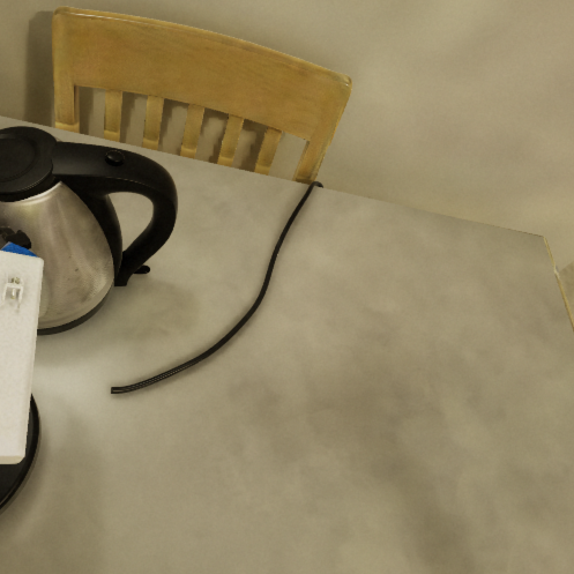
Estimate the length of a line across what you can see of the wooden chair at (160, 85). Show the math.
True span ≈ 41.6 cm
Opposite edges: (53, 61), (338, 125)
Span in pixels = √((338 - 53)² + (125 - 61)²) = 292 px
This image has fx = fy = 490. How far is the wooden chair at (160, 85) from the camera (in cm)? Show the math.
Distance = focal length · true span / span in pixels = 490 · 41.6 / 292 = 69.8 cm
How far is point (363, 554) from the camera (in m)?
0.460
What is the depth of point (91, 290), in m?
0.504
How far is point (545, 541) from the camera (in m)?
0.494
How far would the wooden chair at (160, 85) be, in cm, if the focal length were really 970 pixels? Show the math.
Distance = focal length · true span / span in pixels = 970 · 41.6 / 292 = 138.2 cm
